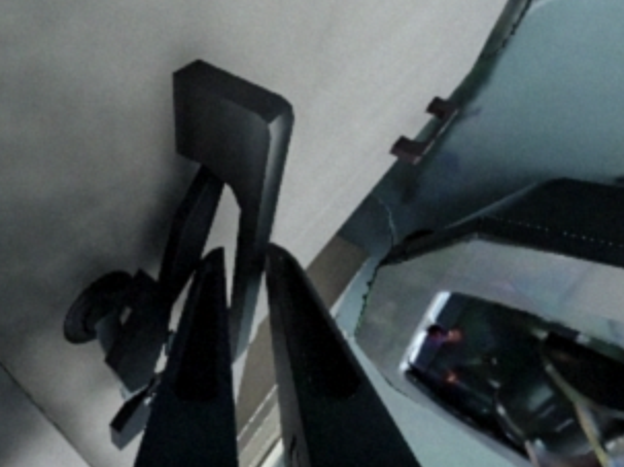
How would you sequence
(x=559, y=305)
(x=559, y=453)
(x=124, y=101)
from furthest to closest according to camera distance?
(x=559, y=453), (x=559, y=305), (x=124, y=101)

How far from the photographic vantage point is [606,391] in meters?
0.632

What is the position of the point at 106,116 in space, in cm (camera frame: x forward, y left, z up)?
(6.9, 3.8, 2.1)

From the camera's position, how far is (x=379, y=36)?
0.651 ft

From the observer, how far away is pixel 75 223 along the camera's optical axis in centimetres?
7.4

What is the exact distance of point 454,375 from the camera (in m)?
0.849

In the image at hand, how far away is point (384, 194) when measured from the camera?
0.920m

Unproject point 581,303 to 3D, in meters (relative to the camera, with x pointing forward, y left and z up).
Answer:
(0.591, -0.300, -0.085)

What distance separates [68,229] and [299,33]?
0.083 meters

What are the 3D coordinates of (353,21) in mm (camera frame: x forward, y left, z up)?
(162, -11, 77)

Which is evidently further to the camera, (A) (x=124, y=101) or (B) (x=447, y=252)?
(B) (x=447, y=252)

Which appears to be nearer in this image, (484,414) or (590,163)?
(590,163)

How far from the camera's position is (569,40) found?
0.637 m

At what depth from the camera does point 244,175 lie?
0.087 metres

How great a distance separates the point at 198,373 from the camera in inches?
3.14

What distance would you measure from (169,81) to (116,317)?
6.1 cm

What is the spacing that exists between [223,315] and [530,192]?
0.706m

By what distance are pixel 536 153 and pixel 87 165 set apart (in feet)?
2.518

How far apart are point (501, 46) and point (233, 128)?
681 mm

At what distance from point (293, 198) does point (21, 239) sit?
0.497 feet

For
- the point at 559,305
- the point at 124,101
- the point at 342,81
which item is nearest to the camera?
the point at 124,101

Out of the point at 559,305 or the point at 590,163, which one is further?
the point at 590,163

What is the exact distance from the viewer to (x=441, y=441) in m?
1.365
